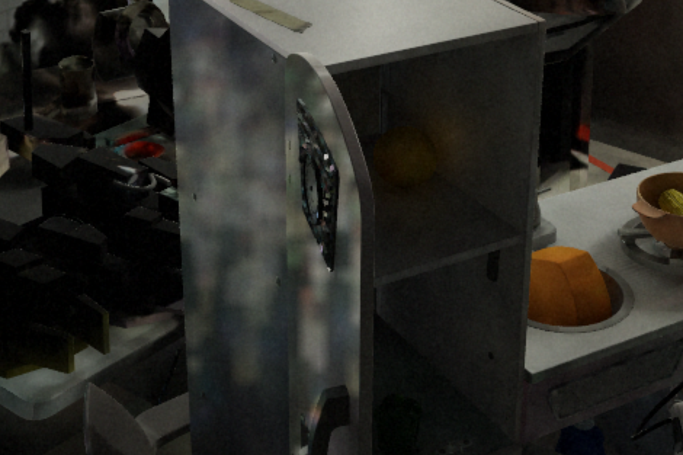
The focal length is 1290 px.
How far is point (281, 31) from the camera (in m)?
1.160
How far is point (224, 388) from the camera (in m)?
1.379
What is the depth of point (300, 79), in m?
1.008
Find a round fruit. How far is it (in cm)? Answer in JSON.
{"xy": [409, 153], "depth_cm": 132.9}
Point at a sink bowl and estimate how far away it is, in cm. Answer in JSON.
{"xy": [615, 292], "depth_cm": 148.7}
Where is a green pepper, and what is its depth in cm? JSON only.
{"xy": [400, 417], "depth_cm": 130.1}
